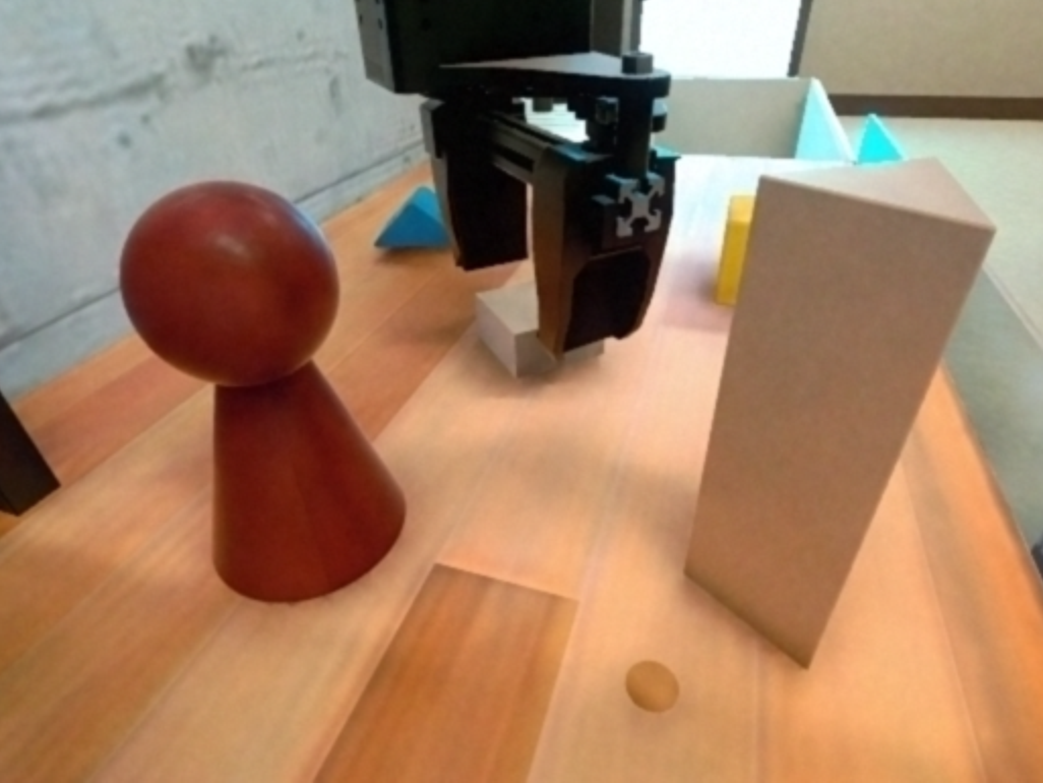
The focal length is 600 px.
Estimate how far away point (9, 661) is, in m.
0.10
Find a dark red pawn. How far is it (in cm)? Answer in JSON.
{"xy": [259, 297], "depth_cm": 8.3}
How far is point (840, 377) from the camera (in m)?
0.07
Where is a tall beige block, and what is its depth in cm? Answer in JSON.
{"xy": [895, 232], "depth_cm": 6.2}
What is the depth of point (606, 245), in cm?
11.8
